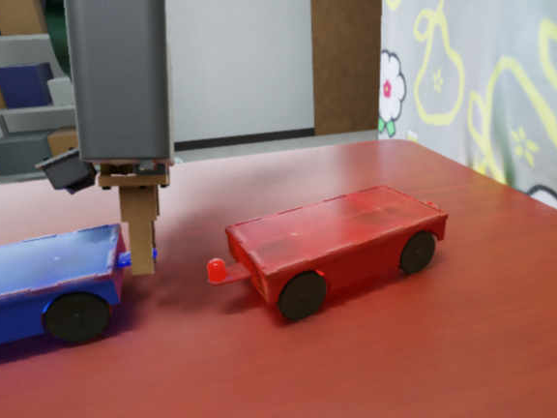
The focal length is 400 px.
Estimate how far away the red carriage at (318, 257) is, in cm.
28.7
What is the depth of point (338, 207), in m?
0.31
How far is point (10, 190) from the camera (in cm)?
51.5
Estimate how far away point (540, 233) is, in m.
0.35
